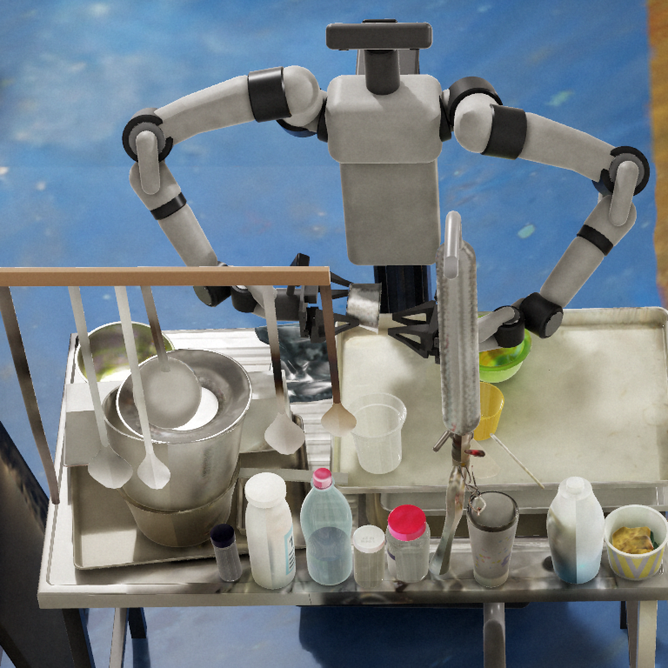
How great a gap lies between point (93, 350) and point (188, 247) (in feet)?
1.131

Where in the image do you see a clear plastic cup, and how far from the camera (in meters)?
(386, 417), 4.553 meters

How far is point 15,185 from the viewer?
6.273 meters

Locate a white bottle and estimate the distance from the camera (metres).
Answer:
(269,554), 4.346 metres

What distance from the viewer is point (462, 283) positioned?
3989mm

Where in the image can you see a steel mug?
[369,317]

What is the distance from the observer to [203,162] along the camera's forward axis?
6.292 meters

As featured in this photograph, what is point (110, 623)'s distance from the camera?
537.3cm

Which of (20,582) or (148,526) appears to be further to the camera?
(20,582)

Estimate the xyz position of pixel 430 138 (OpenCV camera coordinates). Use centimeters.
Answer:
(16.5, -33.6, 452.6)

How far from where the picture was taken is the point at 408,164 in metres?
4.612

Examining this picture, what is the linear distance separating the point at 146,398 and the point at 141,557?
395 mm

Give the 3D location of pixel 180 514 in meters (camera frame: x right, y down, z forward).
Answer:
(-0.256, 0.301, 4.381)

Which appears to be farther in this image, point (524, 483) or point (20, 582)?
point (20, 582)

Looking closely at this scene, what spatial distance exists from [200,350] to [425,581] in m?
0.552

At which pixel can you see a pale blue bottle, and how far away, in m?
(336, 557), 4.352 m

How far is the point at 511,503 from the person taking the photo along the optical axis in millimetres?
4323

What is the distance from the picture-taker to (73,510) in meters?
4.536

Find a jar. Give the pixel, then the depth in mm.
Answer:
(411,564), 4362 mm

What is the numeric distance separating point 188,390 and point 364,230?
2.223ft

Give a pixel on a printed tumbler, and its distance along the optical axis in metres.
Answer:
[492, 544], 4.301 metres

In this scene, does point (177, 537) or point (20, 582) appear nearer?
point (177, 537)

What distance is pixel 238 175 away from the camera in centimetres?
625.4
